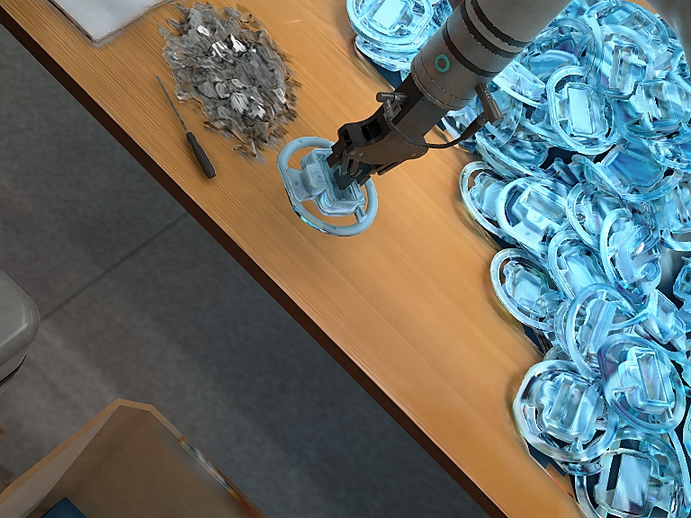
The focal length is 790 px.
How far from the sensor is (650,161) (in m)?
0.898

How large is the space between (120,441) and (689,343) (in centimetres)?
68.3

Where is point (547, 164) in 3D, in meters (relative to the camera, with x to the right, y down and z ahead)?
(0.244, -0.115, 0.957)

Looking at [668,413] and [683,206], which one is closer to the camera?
[668,413]

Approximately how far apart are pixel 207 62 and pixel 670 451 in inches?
23.57

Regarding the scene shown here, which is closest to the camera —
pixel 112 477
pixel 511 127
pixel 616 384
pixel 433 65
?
pixel 433 65

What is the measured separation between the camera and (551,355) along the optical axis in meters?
0.832

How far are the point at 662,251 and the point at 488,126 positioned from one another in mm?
246

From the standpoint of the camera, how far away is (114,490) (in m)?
1.072

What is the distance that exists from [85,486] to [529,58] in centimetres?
82.9

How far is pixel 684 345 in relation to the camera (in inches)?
33.93

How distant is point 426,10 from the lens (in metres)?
0.956

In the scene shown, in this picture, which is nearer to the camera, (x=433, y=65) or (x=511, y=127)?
(x=433, y=65)

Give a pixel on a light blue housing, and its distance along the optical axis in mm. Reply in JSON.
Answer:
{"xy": [520, 299], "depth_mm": 858}

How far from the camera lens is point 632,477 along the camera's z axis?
30.46 inches

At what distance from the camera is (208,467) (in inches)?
36.14

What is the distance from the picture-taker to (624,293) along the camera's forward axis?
0.839m

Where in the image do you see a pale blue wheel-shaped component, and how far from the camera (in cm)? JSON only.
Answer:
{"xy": [323, 186], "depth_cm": 70.3}

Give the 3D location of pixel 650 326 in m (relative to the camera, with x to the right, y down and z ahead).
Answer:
(0.325, 0.072, 0.842)
